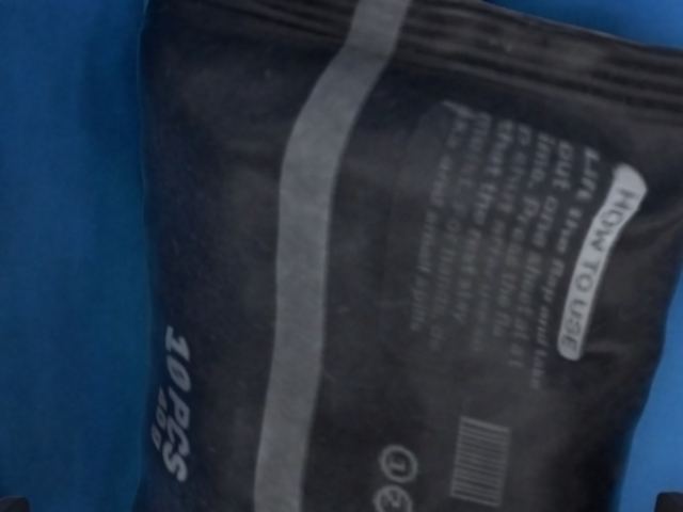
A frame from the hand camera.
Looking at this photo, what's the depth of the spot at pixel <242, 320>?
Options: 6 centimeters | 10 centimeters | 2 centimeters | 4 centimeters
10 centimeters
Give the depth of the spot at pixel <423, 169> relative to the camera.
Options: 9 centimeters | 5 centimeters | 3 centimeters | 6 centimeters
9 centimeters
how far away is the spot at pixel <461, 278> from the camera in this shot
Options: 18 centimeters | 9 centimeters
9 centimeters
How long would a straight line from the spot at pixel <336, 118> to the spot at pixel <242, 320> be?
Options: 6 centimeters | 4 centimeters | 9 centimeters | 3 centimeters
3 centimeters
